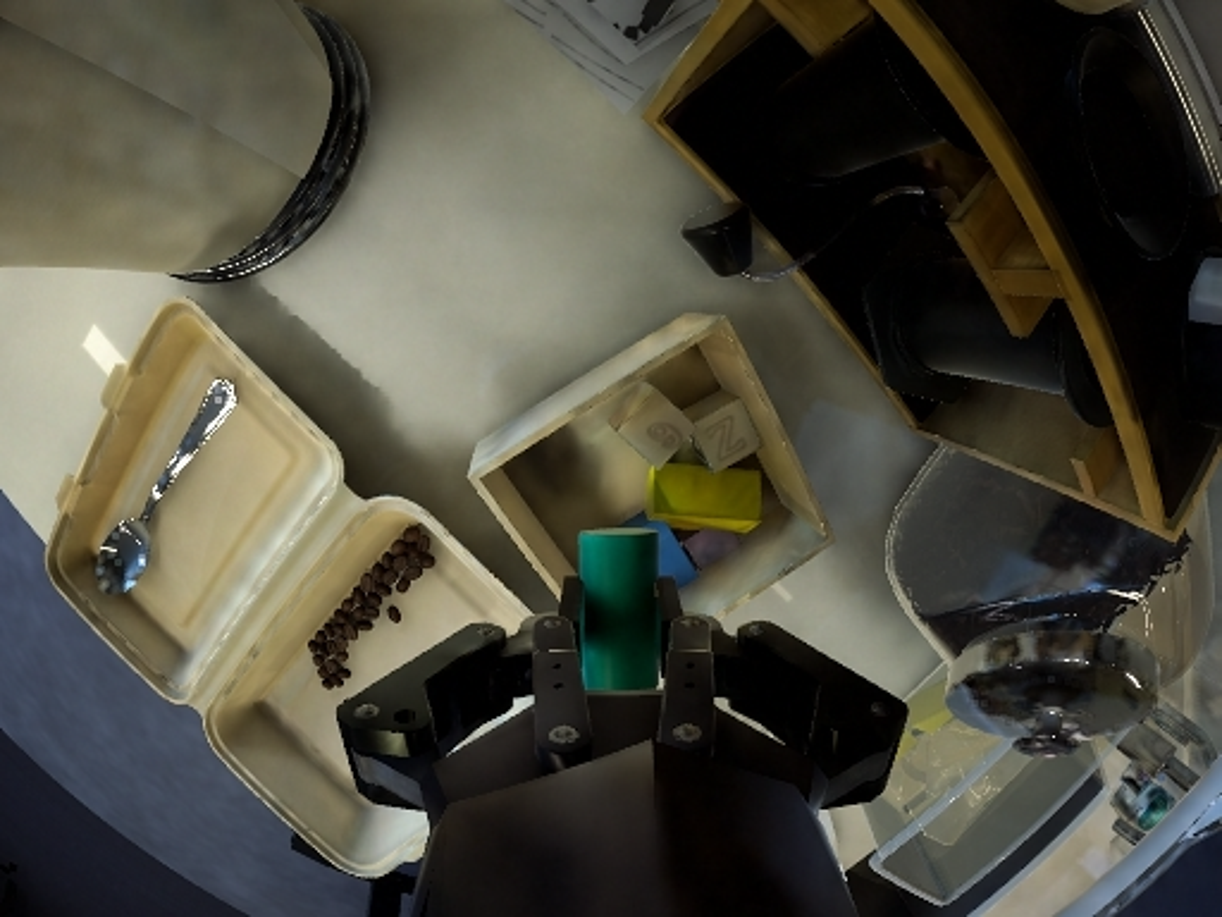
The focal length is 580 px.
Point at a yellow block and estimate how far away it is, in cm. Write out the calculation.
Position in the image: (714, 507)
Edge pixels: (647, 494), (761, 500)
Apparent size = √((761 − 647)² + (500 − 494)²) = 114 px
True size ≈ 6.2 cm
Distance = focal length × true size ÷ apparent size = 580 × 6.2 ÷ 114 = 31.5 cm
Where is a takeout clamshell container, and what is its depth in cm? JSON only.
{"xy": [244, 497], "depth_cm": 28.1}
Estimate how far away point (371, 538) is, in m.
0.285
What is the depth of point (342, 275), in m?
0.268
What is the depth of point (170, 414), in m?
0.267
